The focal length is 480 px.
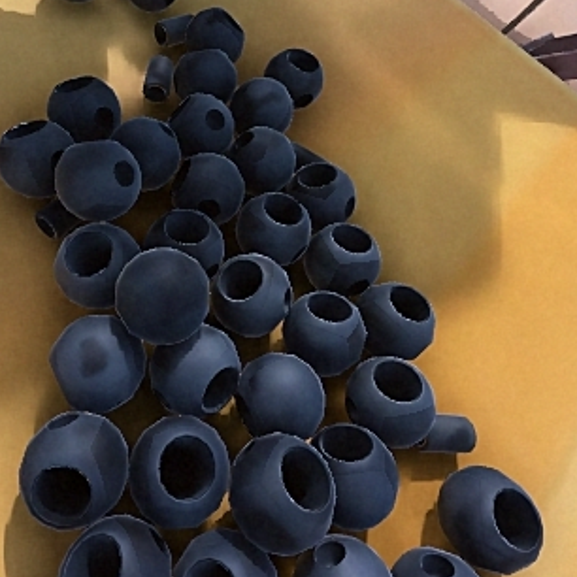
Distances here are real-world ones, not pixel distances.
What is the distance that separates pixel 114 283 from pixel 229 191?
0.111 ft

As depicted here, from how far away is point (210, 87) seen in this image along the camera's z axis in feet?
0.39

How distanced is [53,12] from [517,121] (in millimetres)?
165

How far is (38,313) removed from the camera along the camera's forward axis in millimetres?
96

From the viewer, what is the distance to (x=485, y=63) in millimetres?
193

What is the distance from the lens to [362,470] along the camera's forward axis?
3.67 inches

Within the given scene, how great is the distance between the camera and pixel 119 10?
5.31 inches

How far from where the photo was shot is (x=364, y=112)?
6.19 inches

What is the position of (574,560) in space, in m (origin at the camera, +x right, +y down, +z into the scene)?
(0.058, 0.055, 0.125)

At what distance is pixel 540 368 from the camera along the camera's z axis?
0.14 meters

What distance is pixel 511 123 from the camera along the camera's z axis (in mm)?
183

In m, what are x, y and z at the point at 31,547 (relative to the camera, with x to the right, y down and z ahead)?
(-0.046, 0.043, 0.084)
